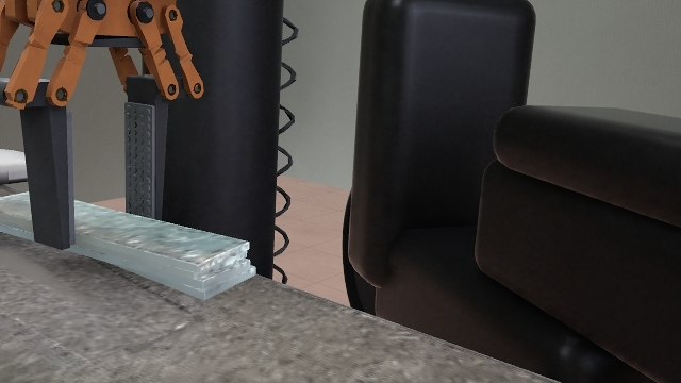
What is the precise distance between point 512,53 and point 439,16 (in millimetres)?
197

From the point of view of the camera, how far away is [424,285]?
1.32 meters

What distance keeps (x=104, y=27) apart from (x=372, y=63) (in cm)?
115.7

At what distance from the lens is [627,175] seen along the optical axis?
2.702 ft

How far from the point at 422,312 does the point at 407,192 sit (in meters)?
0.27

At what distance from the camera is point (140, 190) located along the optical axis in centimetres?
35.6

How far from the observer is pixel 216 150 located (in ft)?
2.34

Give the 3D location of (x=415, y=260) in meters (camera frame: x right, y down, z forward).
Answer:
(0.153, 0.140, 1.362)

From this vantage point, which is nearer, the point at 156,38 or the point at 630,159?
the point at 156,38

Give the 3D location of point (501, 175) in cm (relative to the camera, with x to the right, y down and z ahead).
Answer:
(27.1, -2.8, 112.1)

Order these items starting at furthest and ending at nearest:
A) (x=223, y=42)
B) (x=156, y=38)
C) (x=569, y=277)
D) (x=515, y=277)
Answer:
(x=515, y=277) → (x=569, y=277) → (x=223, y=42) → (x=156, y=38)

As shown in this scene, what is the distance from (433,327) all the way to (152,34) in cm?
105.4

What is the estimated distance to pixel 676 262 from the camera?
2.565ft

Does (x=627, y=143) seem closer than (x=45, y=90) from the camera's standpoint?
No

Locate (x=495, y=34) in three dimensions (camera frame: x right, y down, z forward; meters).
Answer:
(0.333, -0.338, 1.436)

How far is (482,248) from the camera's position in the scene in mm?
1173

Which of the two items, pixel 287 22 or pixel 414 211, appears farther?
pixel 414 211

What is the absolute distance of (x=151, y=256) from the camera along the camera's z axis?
11.62 inches

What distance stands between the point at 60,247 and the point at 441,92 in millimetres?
1189

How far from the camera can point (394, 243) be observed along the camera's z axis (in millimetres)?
1460

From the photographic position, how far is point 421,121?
1.42 meters

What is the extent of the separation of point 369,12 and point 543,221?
658 millimetres

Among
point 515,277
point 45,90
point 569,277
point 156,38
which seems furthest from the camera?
point 515,277
